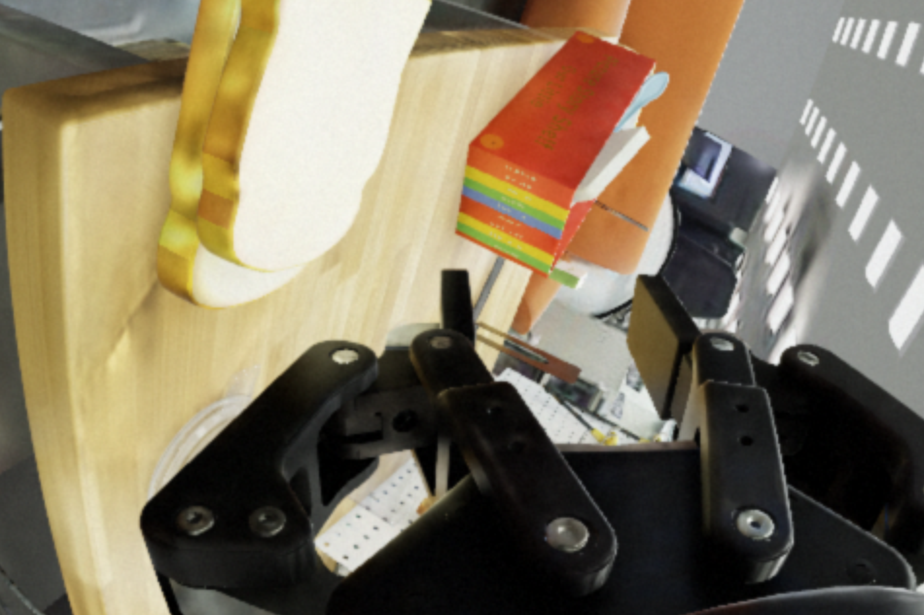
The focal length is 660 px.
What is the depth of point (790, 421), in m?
0.114
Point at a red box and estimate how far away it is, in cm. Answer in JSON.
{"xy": [572, 111], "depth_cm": 56.0}
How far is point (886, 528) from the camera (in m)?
0.079
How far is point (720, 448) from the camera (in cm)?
8.4
